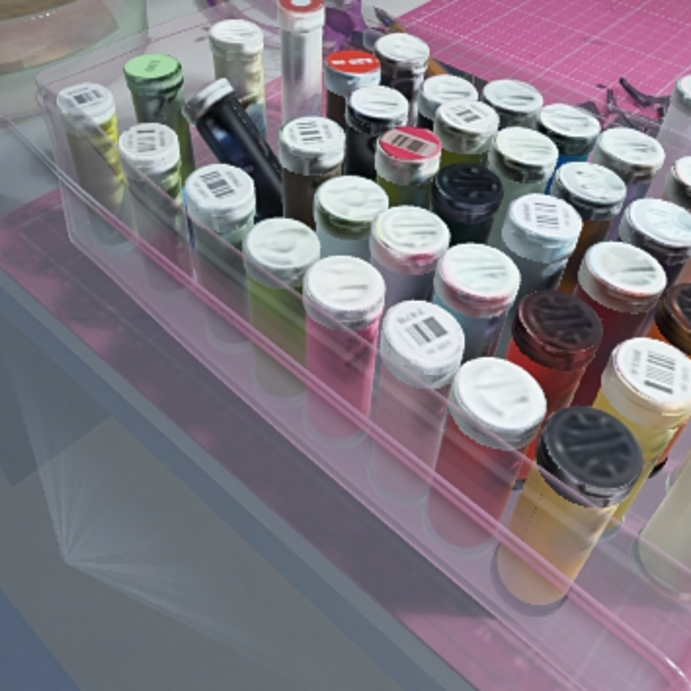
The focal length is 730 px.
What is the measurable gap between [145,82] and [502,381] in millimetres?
156

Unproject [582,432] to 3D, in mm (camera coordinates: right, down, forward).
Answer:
(45, 16, 145)

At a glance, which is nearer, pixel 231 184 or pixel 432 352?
pixel 432 352

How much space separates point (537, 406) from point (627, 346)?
1.01 inches

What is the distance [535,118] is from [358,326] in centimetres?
10.2

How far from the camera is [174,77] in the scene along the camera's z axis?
0.772 ft

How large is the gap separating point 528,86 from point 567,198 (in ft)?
0.188

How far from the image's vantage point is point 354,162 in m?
0.235

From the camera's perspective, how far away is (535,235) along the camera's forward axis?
0.180 metres

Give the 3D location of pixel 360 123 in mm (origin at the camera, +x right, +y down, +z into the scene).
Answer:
(5, -69, 222)

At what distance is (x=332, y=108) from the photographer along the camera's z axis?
0.791 feet

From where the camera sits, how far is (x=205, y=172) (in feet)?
0.632

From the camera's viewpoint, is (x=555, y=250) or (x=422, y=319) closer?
(x=422, y=319)

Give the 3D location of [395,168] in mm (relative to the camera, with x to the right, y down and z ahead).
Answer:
(14, -49, 201)

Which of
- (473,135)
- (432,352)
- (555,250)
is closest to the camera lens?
(432,352)

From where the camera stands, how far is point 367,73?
0.230 meters

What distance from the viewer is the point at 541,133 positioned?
0.221 m

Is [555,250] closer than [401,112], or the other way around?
[555,250]

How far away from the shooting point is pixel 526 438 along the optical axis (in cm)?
14.9

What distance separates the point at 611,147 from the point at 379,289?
92 millimetres

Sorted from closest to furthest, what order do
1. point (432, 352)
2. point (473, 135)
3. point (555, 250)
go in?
point (432, 352)
point (555, 250)
point (473, 135)

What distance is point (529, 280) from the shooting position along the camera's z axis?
19.1 centimetres
